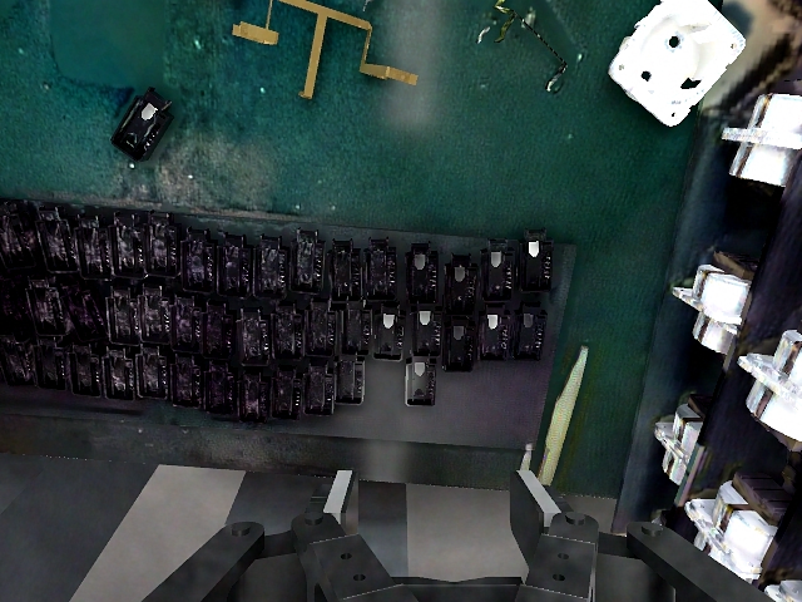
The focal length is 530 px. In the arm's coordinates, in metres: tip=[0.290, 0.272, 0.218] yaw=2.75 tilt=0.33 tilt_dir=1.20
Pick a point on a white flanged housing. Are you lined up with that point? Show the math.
White flanged housing: at (691, 19)
Going straight down, the gripper lands at: (420, 344)
Gap right in the picture ≈ 0.119 m
Gap up in the picture ≈ 0.167 m
Picture right, in the arm's axes = (cos(yaw), sin(yaw)) = (cos(2.75), sin(2.75)) = (-0.924, 0.382)
Picture up, in the arm's axes = (-sin(yaw), cos(yaw)) = (-0.382, -0.924)
Move = gap right × picture right + gap up × picture up = 0.119 × (-0.924, 0.382) + 0.167 × (-0.382, -0.924) = (-0.174, -0.109) m
Goal = tip + move = (0.290, 0.272) + (-0.174, -0.109) = (0.116, 0.163) m
Length of the move = √((-0.174)² + (-0.109)²) = 0.205 m
Lined up (within 0.02 m)? 0.205 ≥ 0.02, so no
